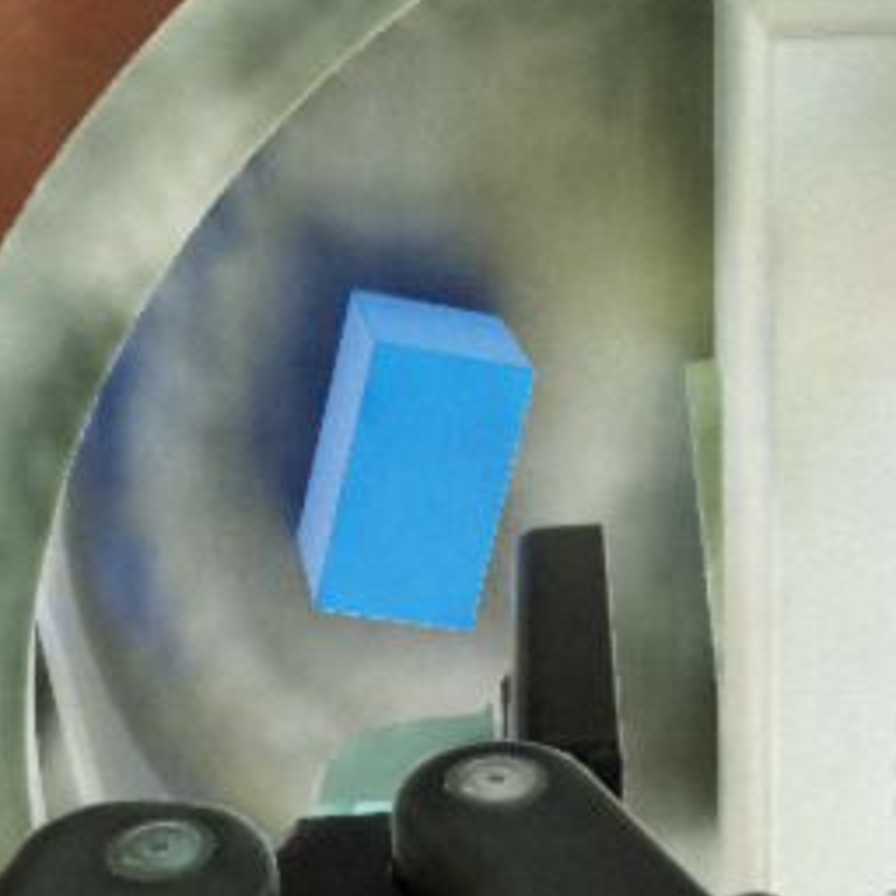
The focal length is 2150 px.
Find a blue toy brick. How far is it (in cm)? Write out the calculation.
Location: (379, 460)
Edge pixels: (379, 618), (448, 308)
Apparent size = √((448 − 379)² + (618 − 308)²) = 318 px
Actual size ≈ 3.2 cm
Distance from the camera = focal length × actual size / apparent size = 2150 × 3.2 / 318 = 21.6 cm
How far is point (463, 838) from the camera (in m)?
0.116
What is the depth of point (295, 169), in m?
0.215
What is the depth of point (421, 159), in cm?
21.8
